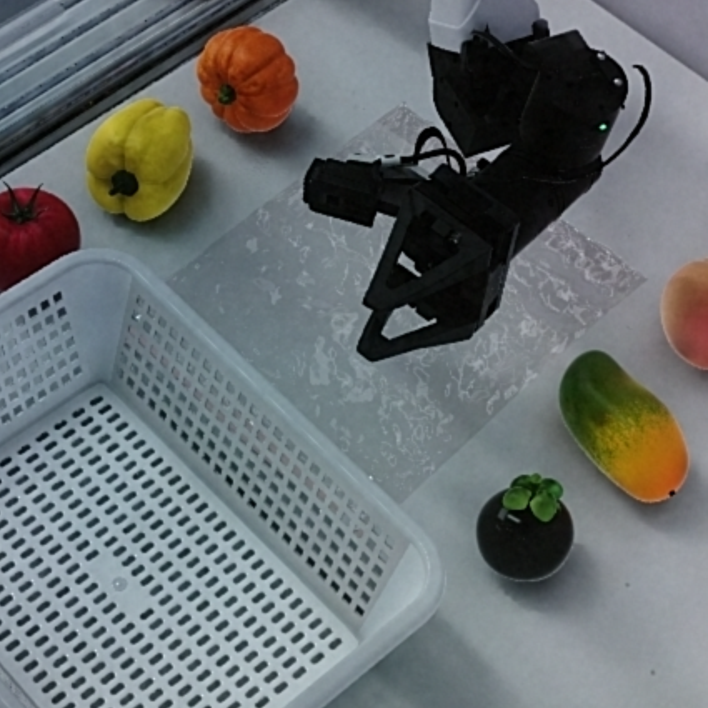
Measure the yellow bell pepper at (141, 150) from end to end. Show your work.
Physical size ≈ 9.1 cm
Opposite edges: (122, 212), (157, 100)
Apparent size = √((157 - 122)² + (212 - 100)²) = 117 px
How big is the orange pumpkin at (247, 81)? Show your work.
Physical size ≈ 8.0 cm
Opposite edges: (236, 28), (259, 131)
Apparent size = √((259 - 236)² + (131 - 28)²) = 106 px
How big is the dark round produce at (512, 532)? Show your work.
Physical size ≈ 6.4 cm
Opposite edges: (476, 544), (570, 514)
Apparent size = √((570 - 476)² + (544 - 514)²) = 99 px
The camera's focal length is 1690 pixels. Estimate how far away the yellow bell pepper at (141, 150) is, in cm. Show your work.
Distance from the camera = focal length · physical size / apparent size = 1690 · 9.1 / 117 = 131.4 cm
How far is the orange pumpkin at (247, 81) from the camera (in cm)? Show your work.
Distance from the camera = focal length · physical size / apparent size = 1690 · 8.0 / 106 = 127.5 cm
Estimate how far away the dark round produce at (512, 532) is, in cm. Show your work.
Distance from the camera = focal length · physical size / apparent size = 1690 · 6.4 / 99 = 109.3 cm
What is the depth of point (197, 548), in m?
1.125
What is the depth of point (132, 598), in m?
1.101
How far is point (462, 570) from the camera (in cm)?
113.4
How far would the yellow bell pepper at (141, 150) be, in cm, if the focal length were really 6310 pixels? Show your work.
Distance from the camera = focal length · physical size / apparent size = 6310 · 9.1 / 117 = 490.8 cm
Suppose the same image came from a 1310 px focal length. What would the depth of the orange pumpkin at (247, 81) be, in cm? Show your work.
Distance from the camera = focal length · physical size / apparent size = 1310 · 8.0 / 106 = 98.9 cm
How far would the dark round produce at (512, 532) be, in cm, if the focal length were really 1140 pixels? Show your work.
Distance from the camera = focal length · physical size / apparent size = 1140 · 6.4 / 99 = 73.7 cm
